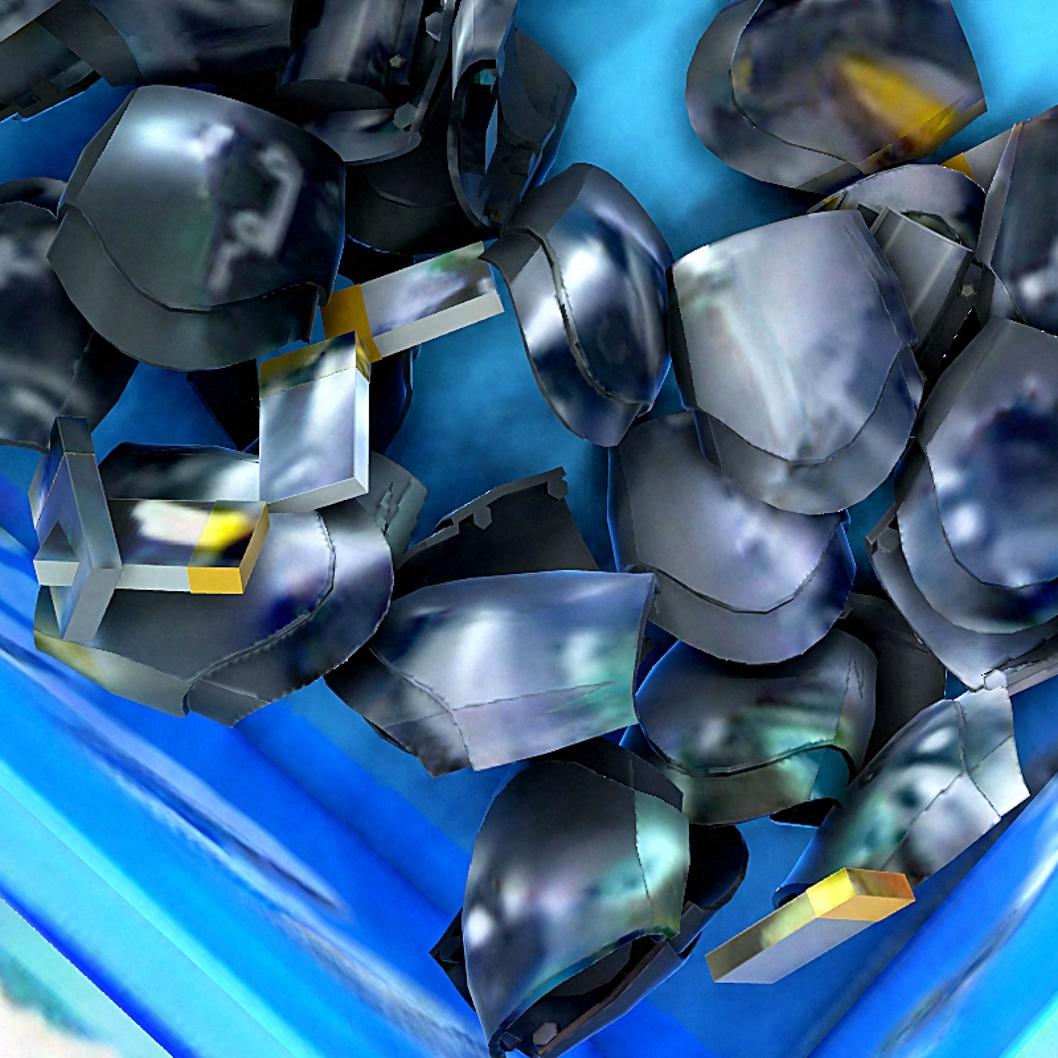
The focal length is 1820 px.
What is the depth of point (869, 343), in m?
0.38
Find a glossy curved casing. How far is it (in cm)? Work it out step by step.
Pixel: (560, 903)
Edge pixels: (464, 943), (679, 789)
Apparent size = √((679 - 464)² + (943 - 789)²) = 264 px
Actual size ≈ 5.0 cm
Depth = focal length · actual size / apparent size = 1820 · 5.0 / 264 = 34.5 cm
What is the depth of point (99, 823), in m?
0.32
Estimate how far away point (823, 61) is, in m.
0.39
